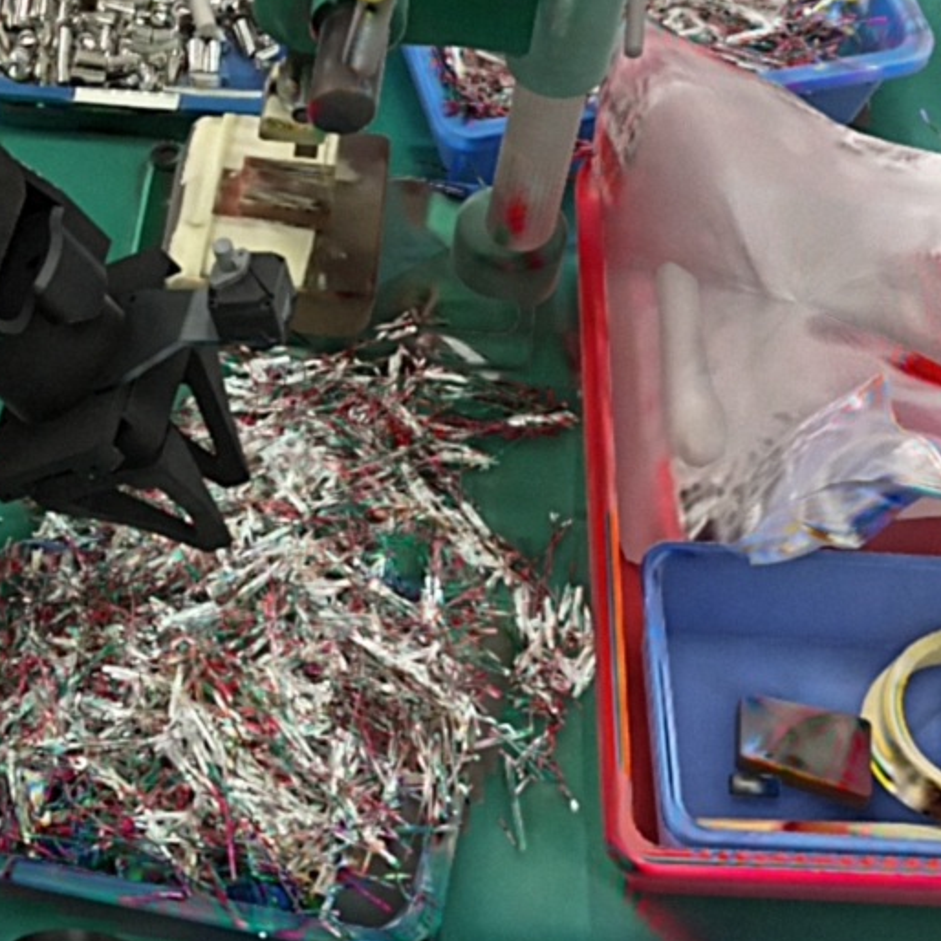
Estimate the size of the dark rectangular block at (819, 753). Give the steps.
Actual size ≈ 5.7 cm
Endpoints: (734, 735), (871, 765)
Size in pixels = √((871 − 734)² + (765 − 735)²) = 140 px
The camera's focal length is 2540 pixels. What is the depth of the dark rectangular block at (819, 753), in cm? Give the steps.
Depth = focal length × actual size ÷ size in pixels = 2540 × 5.7 ÷ 140 = 103.4 cm
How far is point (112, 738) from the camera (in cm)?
103.1
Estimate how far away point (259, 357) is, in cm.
117.8
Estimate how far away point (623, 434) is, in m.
1.138
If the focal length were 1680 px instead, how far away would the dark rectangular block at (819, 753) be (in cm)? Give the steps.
Depth = focal length × actual size ÷ size in pixels = 1680 × 5.7 ÷ 140 = 68.4 cm
